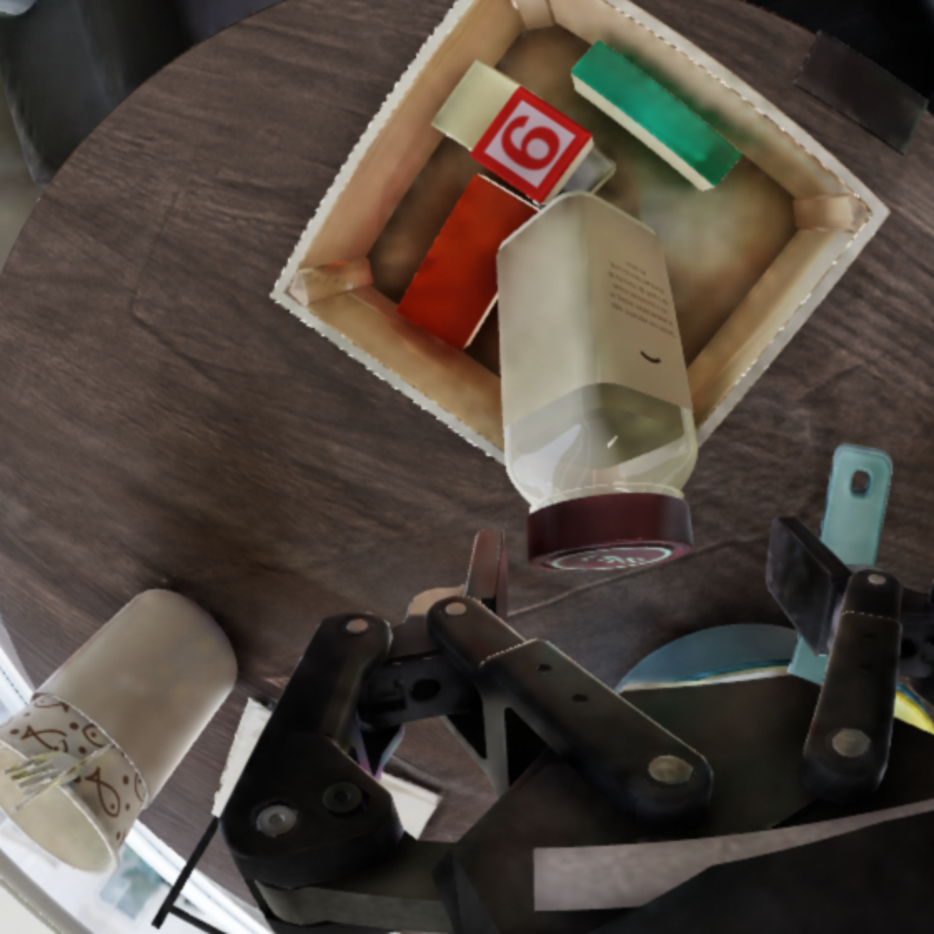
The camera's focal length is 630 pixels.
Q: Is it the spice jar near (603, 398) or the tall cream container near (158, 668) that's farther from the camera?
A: The tall cream container.
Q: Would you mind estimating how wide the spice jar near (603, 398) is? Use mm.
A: ~53 mm.
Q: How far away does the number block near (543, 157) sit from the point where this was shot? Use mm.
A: ~161 mm.
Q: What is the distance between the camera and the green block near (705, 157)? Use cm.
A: ~17.5 cm.
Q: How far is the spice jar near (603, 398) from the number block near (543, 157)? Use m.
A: ~0.070 m.
